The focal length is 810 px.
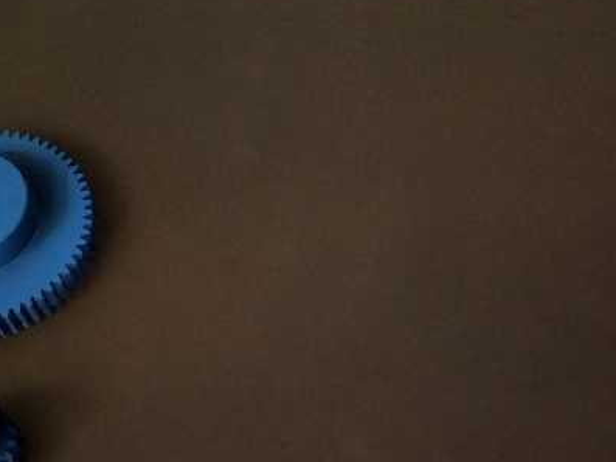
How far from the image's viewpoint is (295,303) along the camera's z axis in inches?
8.77

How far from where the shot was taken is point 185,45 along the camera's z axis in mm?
268

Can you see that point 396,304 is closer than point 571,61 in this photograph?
Yes

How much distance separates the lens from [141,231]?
0.233 m

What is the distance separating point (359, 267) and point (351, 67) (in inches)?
2.88

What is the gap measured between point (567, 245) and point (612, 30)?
88 mm

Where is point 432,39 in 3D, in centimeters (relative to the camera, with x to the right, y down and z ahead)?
(4.1, -6.4, 27.2)

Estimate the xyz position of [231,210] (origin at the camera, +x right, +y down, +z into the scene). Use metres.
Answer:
(-0.022, -0.006, 0.237)

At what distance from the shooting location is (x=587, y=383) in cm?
21.4

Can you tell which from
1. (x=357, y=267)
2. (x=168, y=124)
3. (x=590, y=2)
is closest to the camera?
(x=357, y=267)

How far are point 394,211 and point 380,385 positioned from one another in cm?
5.3

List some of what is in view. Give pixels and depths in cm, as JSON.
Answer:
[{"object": "large blue gear", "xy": [2, 220], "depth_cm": 20.9}]

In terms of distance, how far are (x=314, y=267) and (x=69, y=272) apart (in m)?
0.067

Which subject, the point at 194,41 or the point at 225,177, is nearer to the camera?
the point at 225,177

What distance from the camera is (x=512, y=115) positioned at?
0.844 ft

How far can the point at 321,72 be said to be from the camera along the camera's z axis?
0.264 meters

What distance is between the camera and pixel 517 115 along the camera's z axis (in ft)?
0.844

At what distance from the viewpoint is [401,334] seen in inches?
8.63
